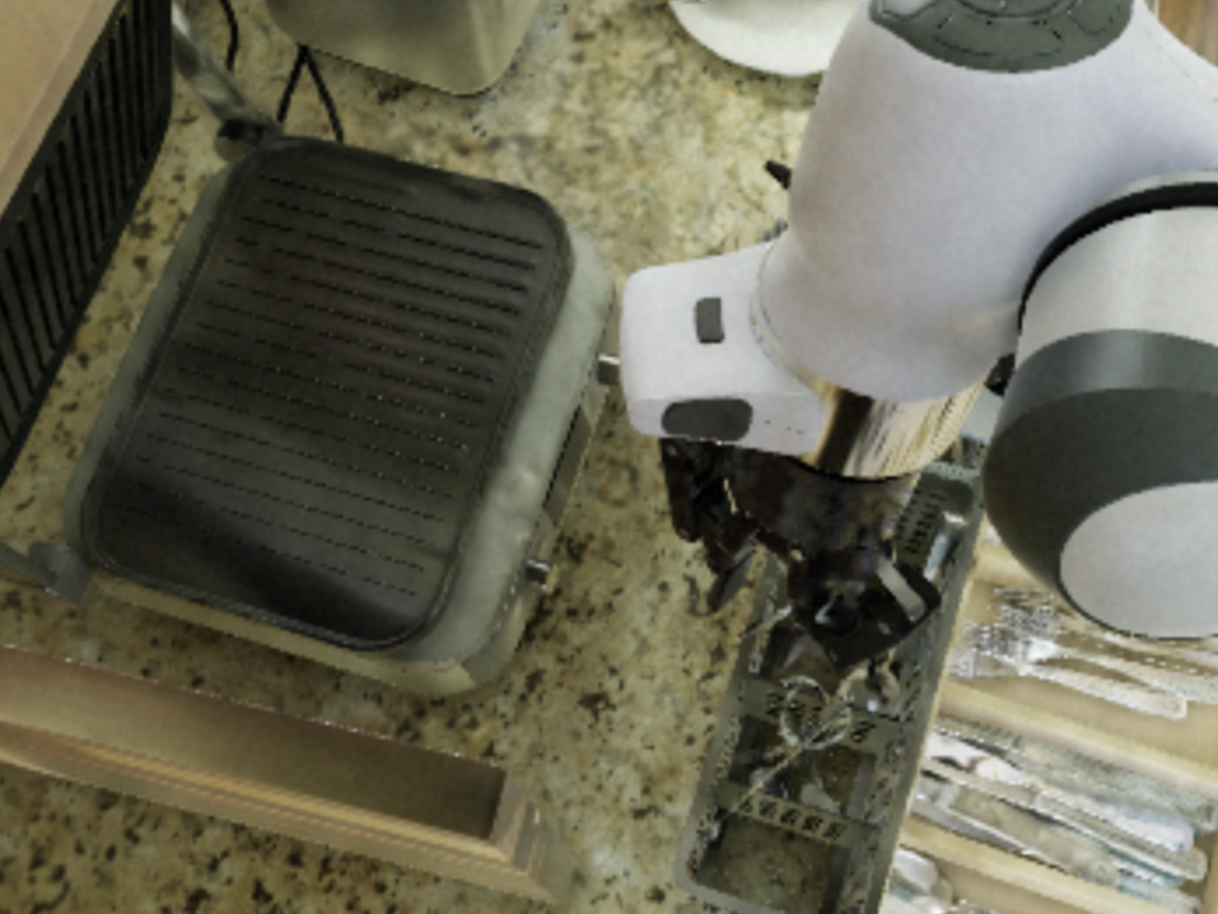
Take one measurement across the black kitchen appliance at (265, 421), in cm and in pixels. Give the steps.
True size: about 30.7 cm
Endpoints: (162, 612), (409, 157)
Size in the image = sqrt((409 - 162)^2 + (612 - 157)^2) = 518 px
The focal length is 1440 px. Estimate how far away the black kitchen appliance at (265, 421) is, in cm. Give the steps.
Depth = focal length * true size / size in the image = 1440 * 30.7 / 518 = 85.3 cm
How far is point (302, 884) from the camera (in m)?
0.828
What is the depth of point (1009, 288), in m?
0.442
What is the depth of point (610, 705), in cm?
84.8
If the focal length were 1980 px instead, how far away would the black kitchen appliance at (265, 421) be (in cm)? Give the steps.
Depth = focal length * true size / size in the image = 1980 * 30.7 / 518 = 117.3 cm
